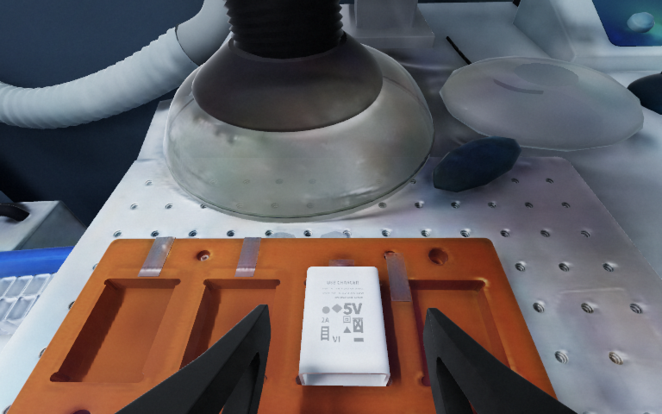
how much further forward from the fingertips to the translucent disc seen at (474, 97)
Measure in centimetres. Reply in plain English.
About 21.5 cm, forward only.

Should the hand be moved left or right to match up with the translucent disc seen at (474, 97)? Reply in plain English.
Pretty sure it's right.

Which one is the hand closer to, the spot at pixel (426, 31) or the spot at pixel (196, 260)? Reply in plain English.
The closer one is the spot at pixel (196, 260).

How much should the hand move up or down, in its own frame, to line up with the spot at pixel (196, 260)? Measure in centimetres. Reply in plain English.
Move 1.5 cm down.

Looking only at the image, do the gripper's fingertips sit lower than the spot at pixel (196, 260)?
Yes.

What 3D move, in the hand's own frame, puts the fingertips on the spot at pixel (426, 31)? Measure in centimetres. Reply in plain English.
Move 11.0 cm right, 11.5 cm up and 41.0 cm forward.

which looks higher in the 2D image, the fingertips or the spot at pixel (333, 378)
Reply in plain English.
The fingertips are higher in the 2D image.

